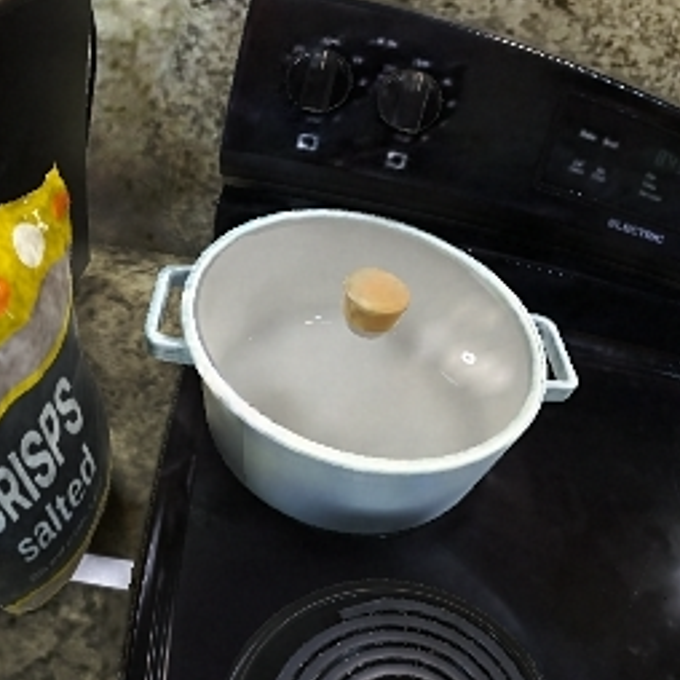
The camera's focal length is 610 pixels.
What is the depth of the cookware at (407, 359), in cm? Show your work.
Physical size: about 24.0 cm
Endpoints: (187, 276), (535, 407)
Apparent size = sqrt((535 - 187)^2 + (407 - 276)^2) = 372 px
Depth = focal length * physical size / apparent size = 610 * 24.0 / 372 = 39.4 cm
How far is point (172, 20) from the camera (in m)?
0.45
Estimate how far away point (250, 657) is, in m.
0.34
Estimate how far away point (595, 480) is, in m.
0.54
